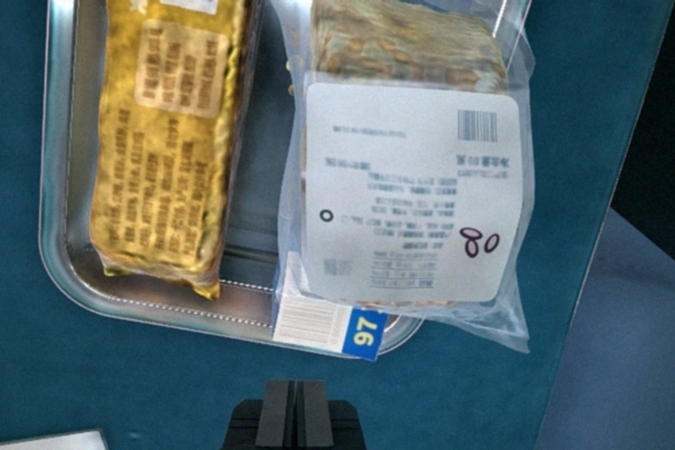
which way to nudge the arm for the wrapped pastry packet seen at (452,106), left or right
Right
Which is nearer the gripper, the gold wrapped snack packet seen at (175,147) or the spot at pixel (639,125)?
The gold wrapped snack packet seen at (175,147)
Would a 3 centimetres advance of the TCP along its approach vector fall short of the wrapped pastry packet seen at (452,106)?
Yes
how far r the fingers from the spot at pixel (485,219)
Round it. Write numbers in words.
Nine centimetres
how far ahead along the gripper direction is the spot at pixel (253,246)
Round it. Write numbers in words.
Seventeen centimetres
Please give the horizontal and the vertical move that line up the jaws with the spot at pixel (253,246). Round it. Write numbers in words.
Two centimetres left, two centimetres up
